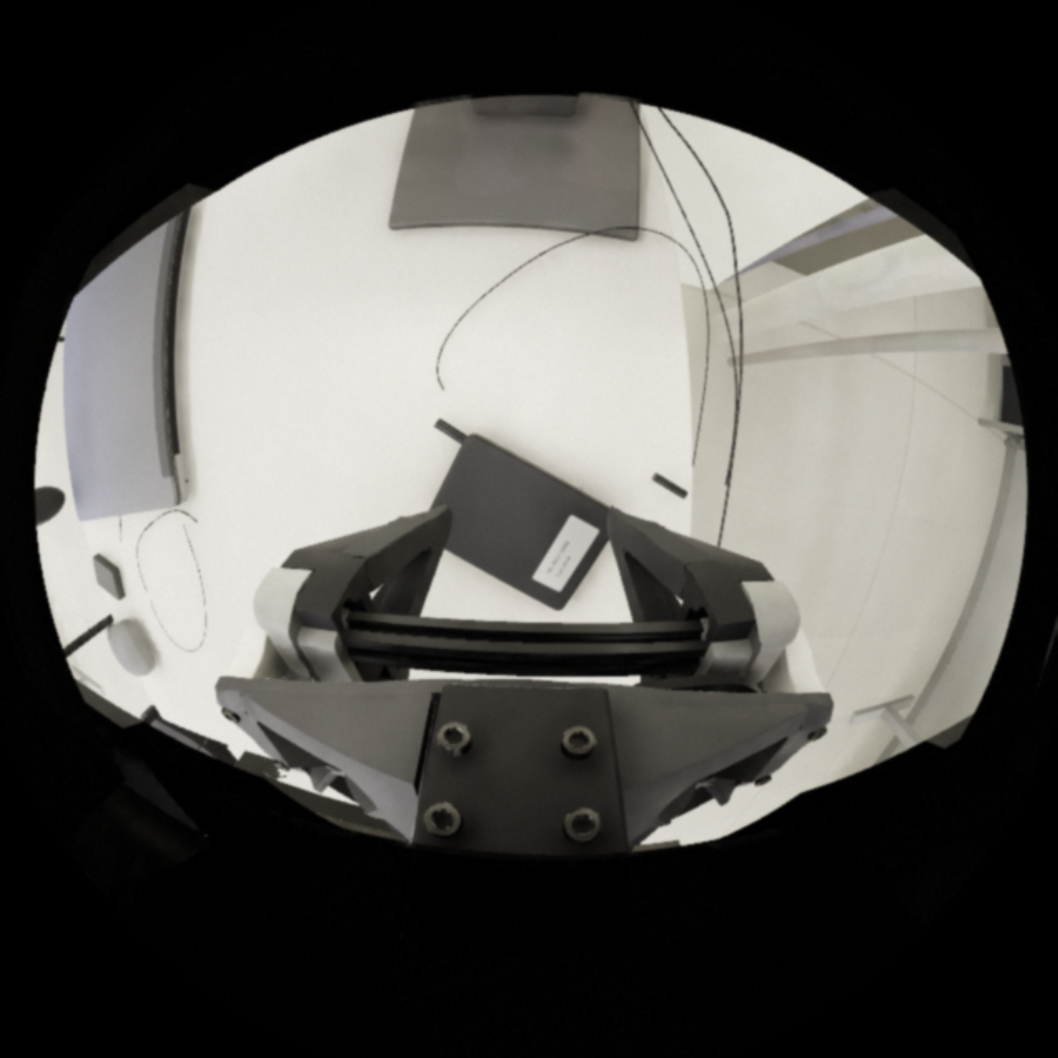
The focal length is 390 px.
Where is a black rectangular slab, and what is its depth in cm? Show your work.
Location: (524, 504)
Edges: (443, 481), (593, 564)
Size in the image = √((593 - 443)² + (564 - 481)²) = 171 px
Actual size ≈ 9.6 cm
Distance = focal length · actual size / size in the image = 390 · 9.6 / 171 = 21.9 cm
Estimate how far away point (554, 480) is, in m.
0.205
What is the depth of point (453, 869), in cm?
3.2
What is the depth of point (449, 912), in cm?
2.7
